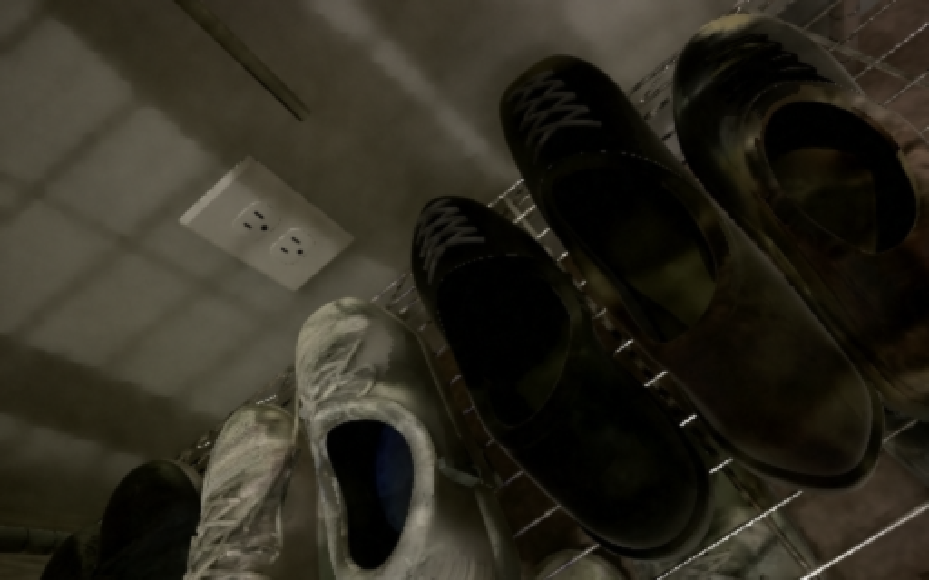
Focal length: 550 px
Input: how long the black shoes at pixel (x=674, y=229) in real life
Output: 29.9 cm
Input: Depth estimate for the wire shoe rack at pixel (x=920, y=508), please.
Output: 24.8 cm
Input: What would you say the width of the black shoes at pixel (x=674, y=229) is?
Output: 7.8 cm
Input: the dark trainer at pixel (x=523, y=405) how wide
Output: 7.3 cm
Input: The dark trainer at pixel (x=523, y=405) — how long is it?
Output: 26.3 cm
